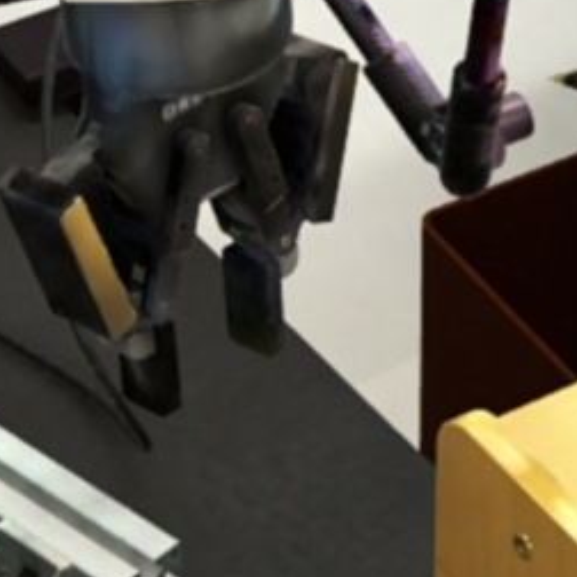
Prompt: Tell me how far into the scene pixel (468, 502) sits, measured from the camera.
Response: about 1.24 m

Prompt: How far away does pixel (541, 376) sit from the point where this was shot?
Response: about 2.03 m

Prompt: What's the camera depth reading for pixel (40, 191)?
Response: about 1.21 m

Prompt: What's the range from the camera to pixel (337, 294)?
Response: about 2.84 m

